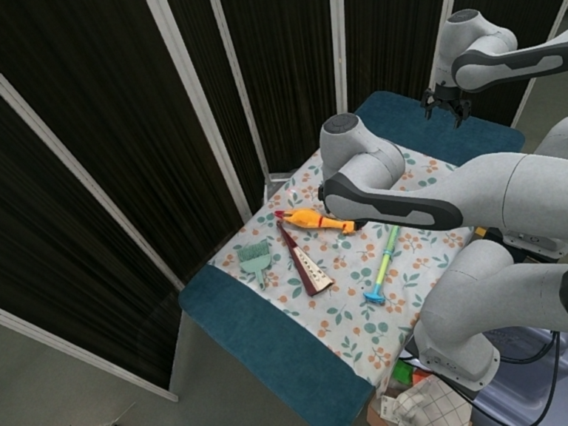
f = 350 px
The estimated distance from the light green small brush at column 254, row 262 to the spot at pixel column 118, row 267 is 1.9 feet.
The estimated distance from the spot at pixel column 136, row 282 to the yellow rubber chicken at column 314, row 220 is 2.7 feet.
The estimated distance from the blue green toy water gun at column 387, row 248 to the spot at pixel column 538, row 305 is 2.1 feet.
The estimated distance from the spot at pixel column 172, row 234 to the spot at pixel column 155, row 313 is 1.2 feet.
